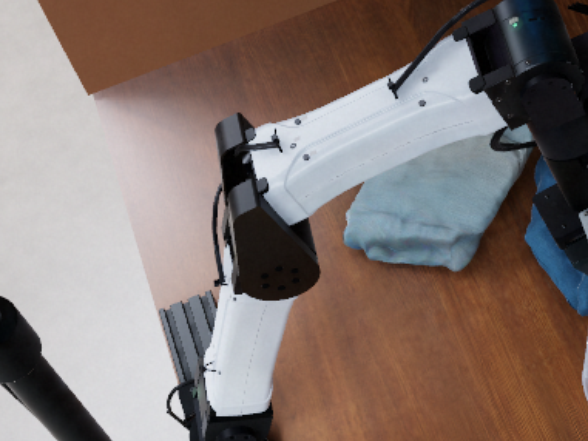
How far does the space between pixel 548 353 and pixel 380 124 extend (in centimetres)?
50.9

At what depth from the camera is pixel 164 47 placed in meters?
1.745

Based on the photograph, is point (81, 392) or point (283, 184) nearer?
point (283, 184)

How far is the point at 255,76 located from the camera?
1.732 meters

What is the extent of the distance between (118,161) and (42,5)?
200 millimetres

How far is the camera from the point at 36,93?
281.3 cm

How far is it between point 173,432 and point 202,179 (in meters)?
0.783

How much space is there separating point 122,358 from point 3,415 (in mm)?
216

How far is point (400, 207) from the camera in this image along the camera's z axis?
152.8 centimetres

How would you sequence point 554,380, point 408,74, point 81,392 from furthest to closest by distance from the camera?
point 81,392
point 554,380
point 408,74

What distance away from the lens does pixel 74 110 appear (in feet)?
9.080

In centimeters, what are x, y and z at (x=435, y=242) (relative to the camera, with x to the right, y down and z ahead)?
(14.6, 2.3, 149.1)

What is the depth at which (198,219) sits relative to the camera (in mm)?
1631

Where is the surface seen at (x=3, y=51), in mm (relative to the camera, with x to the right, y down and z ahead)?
(-575, -335, 2894)

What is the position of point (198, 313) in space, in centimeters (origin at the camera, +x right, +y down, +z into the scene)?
(-10.1, 9.9, 153.7)

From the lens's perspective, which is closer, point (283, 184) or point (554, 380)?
point (283, 184)

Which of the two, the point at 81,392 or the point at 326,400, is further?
the point at 81,392

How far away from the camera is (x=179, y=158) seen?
1.686 m

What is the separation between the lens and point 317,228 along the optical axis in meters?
1.590

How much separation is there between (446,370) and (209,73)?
508 mm

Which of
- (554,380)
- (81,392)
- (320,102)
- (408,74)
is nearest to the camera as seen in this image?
(408,74)

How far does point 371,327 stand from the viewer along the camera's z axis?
150.6cm

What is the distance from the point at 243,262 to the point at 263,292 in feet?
0.150
